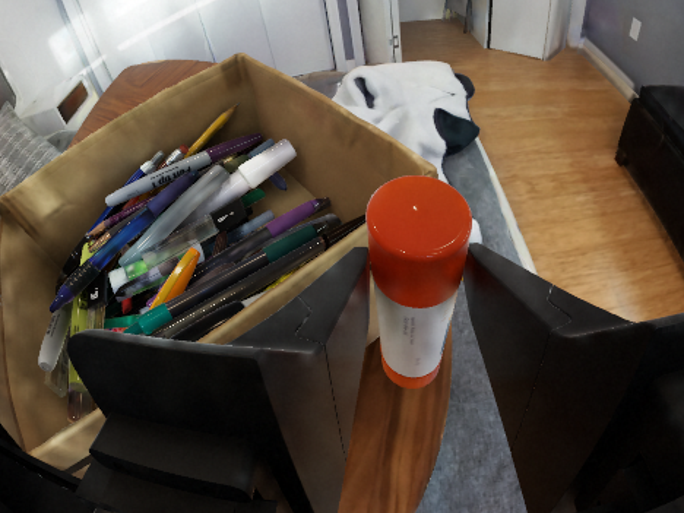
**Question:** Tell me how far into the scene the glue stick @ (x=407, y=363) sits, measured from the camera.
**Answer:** Roughly 13.8cm

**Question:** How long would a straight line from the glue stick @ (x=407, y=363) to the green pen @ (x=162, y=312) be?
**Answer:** Roughly 12.6cm

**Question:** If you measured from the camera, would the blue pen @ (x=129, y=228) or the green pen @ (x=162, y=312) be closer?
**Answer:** The green pen

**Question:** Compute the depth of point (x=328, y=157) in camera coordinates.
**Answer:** Roughly 24.4cm

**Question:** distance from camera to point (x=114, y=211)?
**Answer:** Roughly 25.8cm

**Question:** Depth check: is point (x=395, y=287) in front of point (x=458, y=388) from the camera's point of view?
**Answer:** Yep

